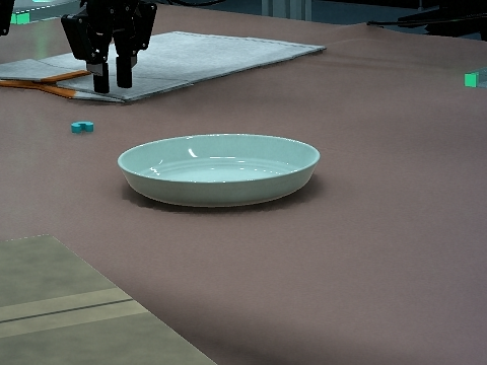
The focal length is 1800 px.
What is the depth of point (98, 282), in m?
1.161
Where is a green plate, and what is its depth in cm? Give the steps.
Position in the image: (200, 171)
Opposite edges: (121, 170), (313, 170)
Apparent span = 313 - 121 = 192 px
True span ≈ 18.4 cm
Depth = focal length * true span / apparent span = 1800 * 18.4 / 192 = 172.5 cm
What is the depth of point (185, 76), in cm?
232.5
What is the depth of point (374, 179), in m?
1.795
